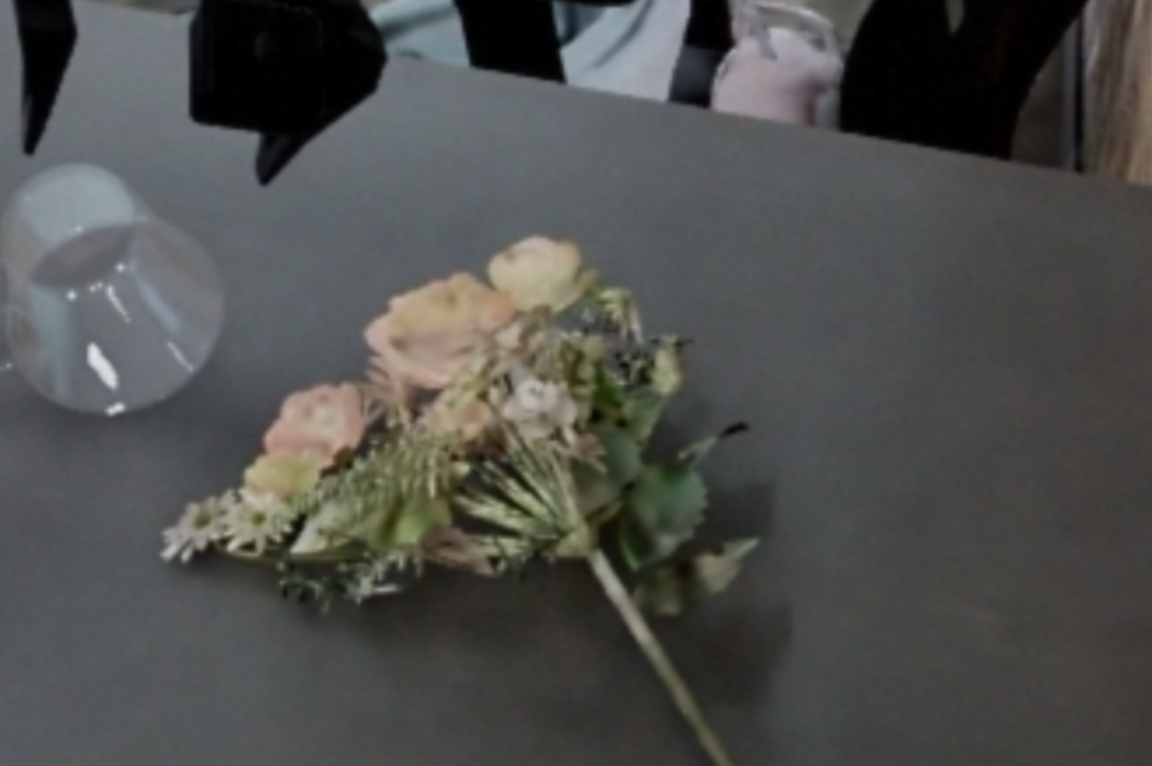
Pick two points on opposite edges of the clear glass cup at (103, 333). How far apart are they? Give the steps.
Real size ≈ 8.8 cm
Opposite edges: (2, 259), (178, 388)
Size in the image = √((178 - 2)² + (388 - 259)²) = 218 px
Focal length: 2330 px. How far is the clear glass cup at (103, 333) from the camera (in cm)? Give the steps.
Distance from the camera = focal length · real size / size in the image = 2330 · 8.8 / 218 = 94.1 cm
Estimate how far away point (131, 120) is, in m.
1.150
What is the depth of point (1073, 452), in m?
0.990
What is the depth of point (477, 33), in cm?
155.9
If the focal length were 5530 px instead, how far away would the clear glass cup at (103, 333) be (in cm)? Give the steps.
Distance from the camera = focal length · real size / size in the image = 5530 · 8.8 / 218 = 223.2 cm
